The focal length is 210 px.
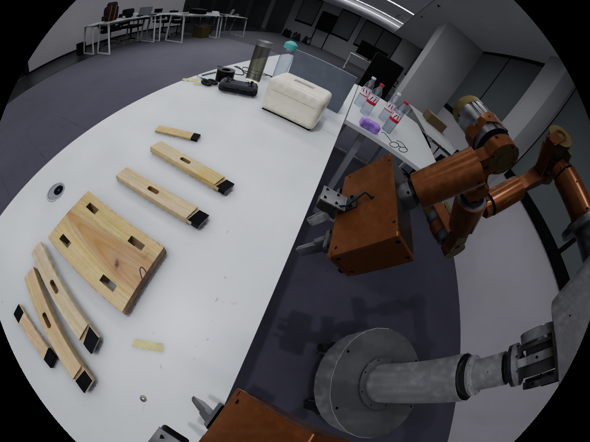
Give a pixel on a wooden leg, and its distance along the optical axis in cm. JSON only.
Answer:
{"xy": [151, 189], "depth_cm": 37.1}

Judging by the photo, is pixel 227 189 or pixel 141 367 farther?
pixel 227 189

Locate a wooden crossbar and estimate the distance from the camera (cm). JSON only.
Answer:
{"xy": [189, 134], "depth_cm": 50.3}

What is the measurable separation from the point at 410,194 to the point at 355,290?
4.108ft

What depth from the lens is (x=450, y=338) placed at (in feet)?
4.455

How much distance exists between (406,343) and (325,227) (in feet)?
3.148

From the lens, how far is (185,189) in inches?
16.48

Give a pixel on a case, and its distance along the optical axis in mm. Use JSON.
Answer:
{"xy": [278, 100], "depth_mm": 678}

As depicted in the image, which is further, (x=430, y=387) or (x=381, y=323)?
(x=381, y=323)

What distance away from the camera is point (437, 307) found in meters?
1.505

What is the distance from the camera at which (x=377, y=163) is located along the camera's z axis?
28.0 centimetres

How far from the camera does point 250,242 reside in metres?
0.407

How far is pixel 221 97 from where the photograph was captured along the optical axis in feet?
2.281

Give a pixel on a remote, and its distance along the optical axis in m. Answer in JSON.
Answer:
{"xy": [236, 88], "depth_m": 0.707}

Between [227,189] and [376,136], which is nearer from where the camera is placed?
[227,189]

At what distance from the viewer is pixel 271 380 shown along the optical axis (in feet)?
2.786

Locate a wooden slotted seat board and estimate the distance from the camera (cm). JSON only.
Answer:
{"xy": [105, 260], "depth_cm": 25.0}

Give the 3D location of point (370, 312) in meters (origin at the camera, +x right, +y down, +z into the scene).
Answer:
(0.501, 0.605, 1.270)

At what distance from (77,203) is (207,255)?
30.4 cm

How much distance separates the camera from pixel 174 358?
0.241 m

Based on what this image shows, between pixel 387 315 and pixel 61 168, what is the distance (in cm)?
178.3

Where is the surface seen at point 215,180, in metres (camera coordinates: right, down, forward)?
(-0.171, -0.086, 0.433)
